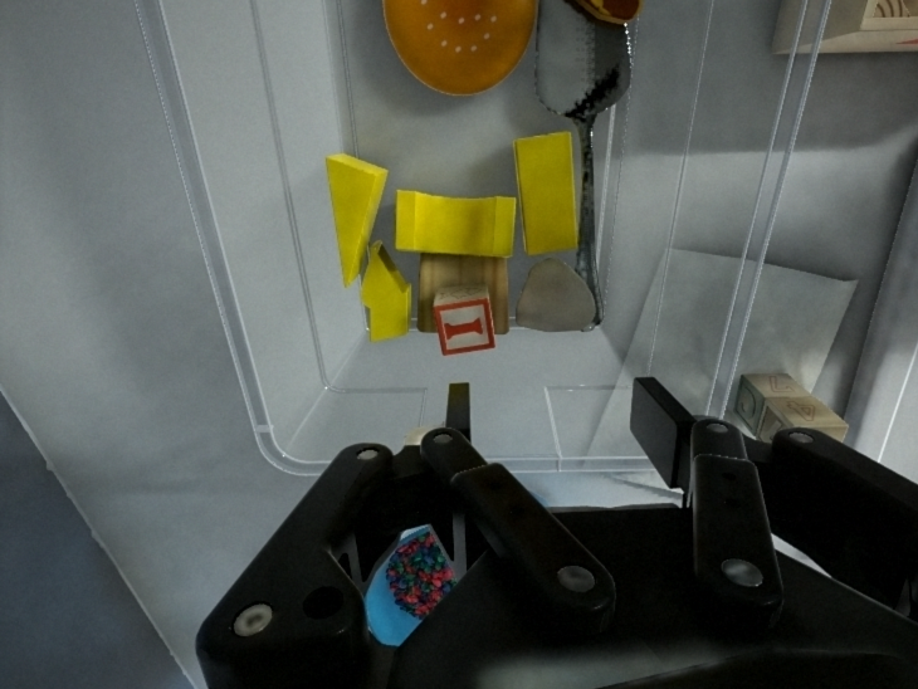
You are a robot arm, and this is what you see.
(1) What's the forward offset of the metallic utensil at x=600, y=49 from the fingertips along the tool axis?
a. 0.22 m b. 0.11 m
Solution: b
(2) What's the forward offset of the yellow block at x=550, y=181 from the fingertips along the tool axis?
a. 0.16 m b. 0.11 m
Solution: b
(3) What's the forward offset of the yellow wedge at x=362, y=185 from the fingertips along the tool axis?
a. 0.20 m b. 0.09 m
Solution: b
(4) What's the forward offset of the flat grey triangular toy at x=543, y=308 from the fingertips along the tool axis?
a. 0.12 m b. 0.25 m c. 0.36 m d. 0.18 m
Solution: a
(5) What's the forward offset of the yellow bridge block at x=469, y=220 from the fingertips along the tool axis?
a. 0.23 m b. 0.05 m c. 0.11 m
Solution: c
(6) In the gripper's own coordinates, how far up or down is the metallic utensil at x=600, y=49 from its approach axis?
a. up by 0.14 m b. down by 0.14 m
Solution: a
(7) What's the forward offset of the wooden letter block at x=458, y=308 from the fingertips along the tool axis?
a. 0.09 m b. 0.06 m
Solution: a
